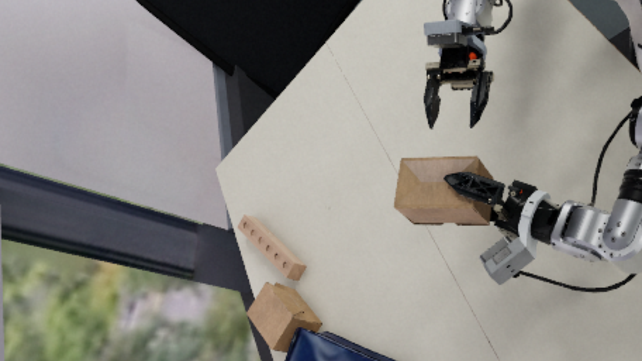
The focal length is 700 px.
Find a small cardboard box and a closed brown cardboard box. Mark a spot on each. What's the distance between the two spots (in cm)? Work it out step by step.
Small cardboard box: at (428, 192), depth ≈ 84.8 cm
Closed brown cardboard box: at (275, 316), depth ≈ 116.5 cm
Gap in the image plane ≈ 33.5 cm
Depth gap = 116.5 - 84.8 = 31.7 cm
Straight-line distance = √(gap in the image plane² + depth gap²) = √(33.5² + 31.7²) = 46.1 cm
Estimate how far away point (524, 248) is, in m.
0.789
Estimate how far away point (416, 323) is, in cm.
106.4
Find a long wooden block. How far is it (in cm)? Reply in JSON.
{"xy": [272, 248], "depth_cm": 129.0}
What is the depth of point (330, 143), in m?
1.333
